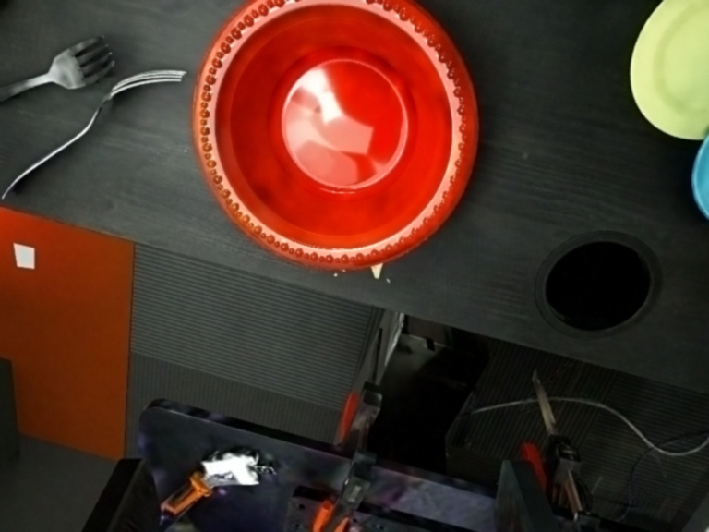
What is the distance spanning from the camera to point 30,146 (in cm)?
40.8

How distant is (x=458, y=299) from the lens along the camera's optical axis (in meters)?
0.41

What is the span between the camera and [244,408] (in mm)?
1448

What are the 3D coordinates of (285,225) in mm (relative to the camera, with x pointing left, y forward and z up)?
(47, 356, 28)

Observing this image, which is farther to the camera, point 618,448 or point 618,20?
point 618,448

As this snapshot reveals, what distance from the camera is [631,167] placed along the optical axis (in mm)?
349

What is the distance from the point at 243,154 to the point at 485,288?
0.668 feet

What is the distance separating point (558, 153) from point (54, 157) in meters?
0.38

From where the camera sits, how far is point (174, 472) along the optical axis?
505mm

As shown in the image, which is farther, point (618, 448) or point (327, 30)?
point (618, 448)

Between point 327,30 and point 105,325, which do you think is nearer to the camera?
point 327,30

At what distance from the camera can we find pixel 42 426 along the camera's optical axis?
158.7 cm

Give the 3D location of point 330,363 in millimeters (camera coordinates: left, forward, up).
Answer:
(61, 1347, -252)

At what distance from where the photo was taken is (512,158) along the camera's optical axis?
0.36m

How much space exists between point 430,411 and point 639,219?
1.367 ft

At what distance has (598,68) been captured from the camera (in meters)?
0.33

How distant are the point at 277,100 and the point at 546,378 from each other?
44.12 inches
